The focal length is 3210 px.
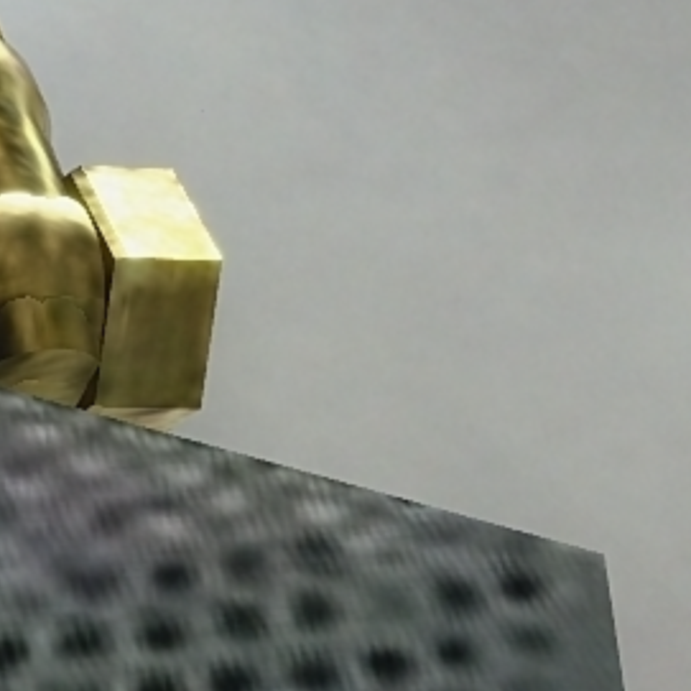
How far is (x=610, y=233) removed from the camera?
1.162 feet

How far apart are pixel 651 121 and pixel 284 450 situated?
0.09 meters

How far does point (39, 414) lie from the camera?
0.23 meters

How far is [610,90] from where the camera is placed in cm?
37.9

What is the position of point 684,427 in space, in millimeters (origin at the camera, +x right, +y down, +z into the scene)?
(34, 8, 330)

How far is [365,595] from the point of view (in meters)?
0.22

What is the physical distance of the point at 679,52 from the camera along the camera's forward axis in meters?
0.39

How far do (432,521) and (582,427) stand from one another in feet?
0.30

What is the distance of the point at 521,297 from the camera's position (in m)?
0.34

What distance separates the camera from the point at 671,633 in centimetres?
30.2

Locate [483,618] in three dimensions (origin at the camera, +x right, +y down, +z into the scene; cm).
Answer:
(1.0, 1.9, 22.6)

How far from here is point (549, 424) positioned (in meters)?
0.32

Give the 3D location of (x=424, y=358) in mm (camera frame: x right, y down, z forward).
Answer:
(8, 1, 323)

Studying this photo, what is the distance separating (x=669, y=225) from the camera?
360mm
